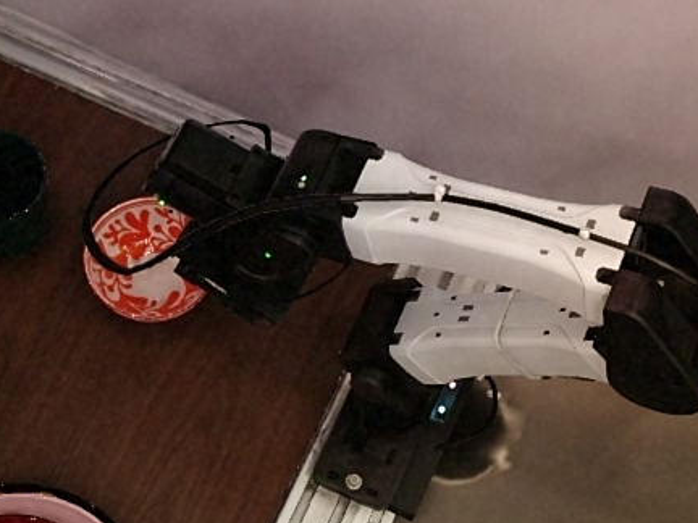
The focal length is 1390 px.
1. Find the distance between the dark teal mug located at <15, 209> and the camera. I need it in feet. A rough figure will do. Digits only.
4
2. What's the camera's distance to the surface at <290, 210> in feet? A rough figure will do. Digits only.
3
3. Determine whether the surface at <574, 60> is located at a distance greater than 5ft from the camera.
no
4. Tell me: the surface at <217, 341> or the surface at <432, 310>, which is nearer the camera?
surface at <432, 310>
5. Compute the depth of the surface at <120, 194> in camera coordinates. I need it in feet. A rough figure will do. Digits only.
4
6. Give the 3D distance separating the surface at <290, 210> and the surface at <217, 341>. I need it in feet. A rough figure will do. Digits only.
1
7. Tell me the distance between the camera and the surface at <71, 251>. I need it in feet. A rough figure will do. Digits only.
4
